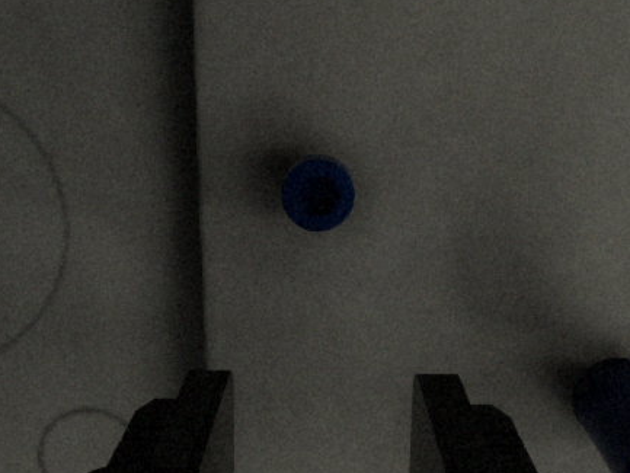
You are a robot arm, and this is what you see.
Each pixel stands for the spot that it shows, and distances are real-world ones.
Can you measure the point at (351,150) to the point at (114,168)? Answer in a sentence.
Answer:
The distance is about 50 millimeters.
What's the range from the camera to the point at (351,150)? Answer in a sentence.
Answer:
It's about 184 millimeters away.
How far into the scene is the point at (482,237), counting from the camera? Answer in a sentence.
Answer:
It's about 187 millimeters away.
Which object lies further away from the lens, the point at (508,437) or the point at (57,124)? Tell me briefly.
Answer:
Looks like the point at (57,124).
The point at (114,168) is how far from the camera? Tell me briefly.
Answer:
Somewhere near 199 millimeters.
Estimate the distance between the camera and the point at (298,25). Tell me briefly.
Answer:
Close to 179 millimeters.
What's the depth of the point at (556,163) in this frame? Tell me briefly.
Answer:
Approximately 184 millimeters.
